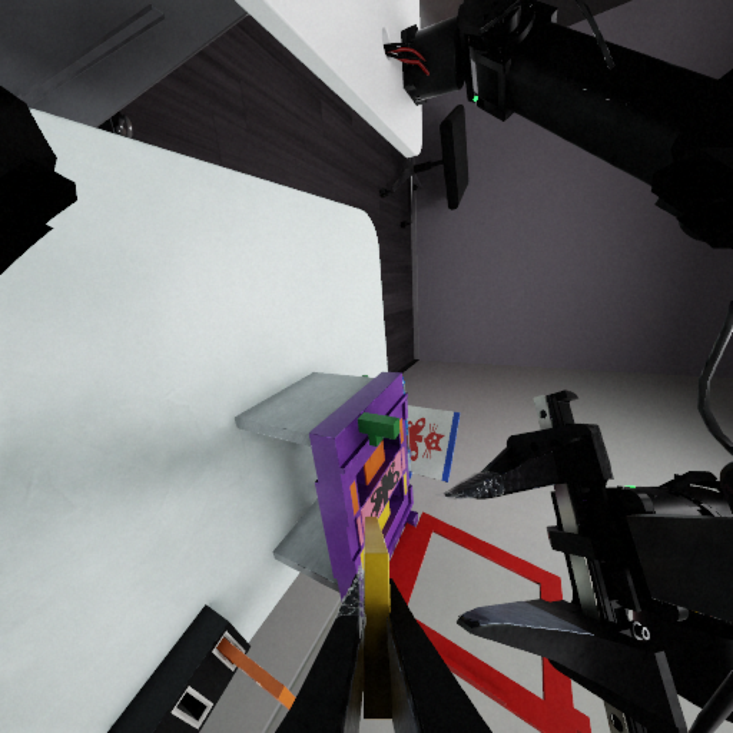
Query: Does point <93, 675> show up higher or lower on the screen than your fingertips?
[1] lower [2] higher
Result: [1] lower
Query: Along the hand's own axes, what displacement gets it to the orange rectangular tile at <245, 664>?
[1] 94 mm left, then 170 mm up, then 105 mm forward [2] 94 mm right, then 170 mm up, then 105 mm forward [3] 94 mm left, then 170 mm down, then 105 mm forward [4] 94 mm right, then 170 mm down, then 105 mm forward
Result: [3] 94 mm left, then 170 mm down, then 105 mm forward
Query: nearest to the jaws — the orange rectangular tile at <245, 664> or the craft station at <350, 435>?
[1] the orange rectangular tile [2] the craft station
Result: [2] the craft station
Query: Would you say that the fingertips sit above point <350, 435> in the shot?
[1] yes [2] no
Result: [2] no
